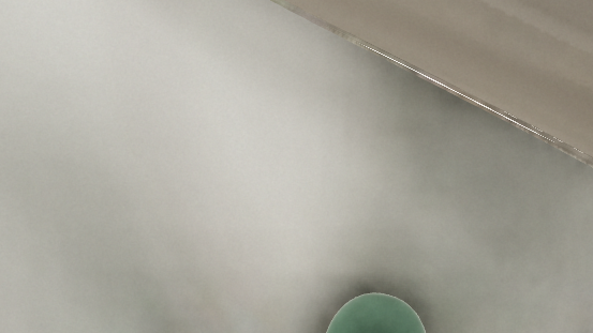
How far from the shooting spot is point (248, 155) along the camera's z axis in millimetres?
138

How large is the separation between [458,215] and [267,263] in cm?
4.0

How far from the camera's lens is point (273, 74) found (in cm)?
12.8

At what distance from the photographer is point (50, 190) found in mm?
152

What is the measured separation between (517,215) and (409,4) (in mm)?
50

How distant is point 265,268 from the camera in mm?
150

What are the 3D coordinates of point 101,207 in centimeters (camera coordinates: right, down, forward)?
(-3.9, 0.8, 15.1)

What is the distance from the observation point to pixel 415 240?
0.138m

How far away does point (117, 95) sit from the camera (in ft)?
0.452

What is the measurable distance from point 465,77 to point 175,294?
9.3 cm

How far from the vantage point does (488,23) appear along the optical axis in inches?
4.03

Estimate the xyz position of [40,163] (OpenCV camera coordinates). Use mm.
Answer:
(-50, -1, 150)

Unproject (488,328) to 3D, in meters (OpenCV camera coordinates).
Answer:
(0.038, 0.032, 0.144)

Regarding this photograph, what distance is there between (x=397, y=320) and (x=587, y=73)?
0.184ft

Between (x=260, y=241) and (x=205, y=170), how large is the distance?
0.71 inches

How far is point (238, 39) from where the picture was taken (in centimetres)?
12.6

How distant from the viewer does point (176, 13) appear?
0.127 m

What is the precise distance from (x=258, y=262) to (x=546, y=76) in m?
0.073
